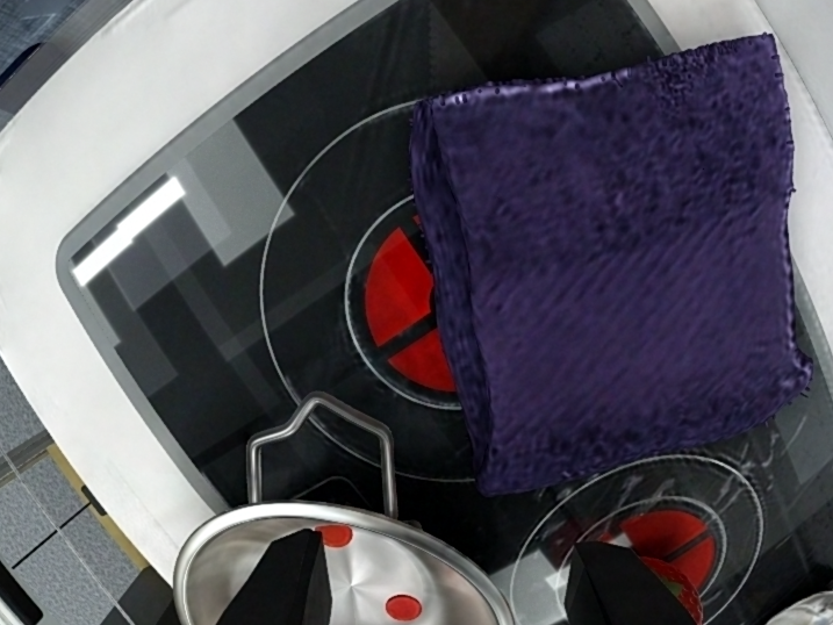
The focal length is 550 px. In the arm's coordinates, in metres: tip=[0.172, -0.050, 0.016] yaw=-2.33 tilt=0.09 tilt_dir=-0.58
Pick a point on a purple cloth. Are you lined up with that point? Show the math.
Purple cloth: at (614, 345)
Where the gripper would land: (449, 482)
Offset right in the picture ≈ 0.040 m
Offset up in the picture ≈ 0.045 m
Picture right, in the arm's axes = (cos(yaw), sin(yaw)) = (cos(-2.33), sin(-2.33)) = (-0.688, -0.725)
Picture up, in the arm's axes = (-sin(yaw), cos(yaw)) = (0.725, -0.688)
Move = offset right · picture right + offset up · picture up = 0.040 · (-0.688, -0.725) + 0.045 · (0.725, -0.688) = (0.005, -0.060) m
Goal = tip + move = (0.172, -0.050) + (0.005, -0.060) = (0.177, -0.110) m
Length of the move = √(0.005² + (-0.060)²) = 0.060 m
Lined up (within 0.02 m)? 0.060 ≥ 0.02, so no
